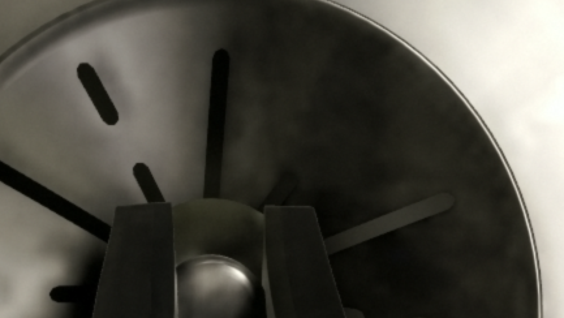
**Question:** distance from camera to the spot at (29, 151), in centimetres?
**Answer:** Depth: 10.2 centimetres.

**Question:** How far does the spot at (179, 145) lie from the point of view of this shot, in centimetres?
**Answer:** It's roughly 11.1 centimetres from the lens.

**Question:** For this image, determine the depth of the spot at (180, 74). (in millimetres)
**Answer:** Roughly 106 millimetres.

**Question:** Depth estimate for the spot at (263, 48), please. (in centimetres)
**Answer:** 10.6 centimetres, roughly.

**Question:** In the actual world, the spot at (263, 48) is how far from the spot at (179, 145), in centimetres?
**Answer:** Looks like 1.8 centimetres.

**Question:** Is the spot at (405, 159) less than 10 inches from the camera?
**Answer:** yes

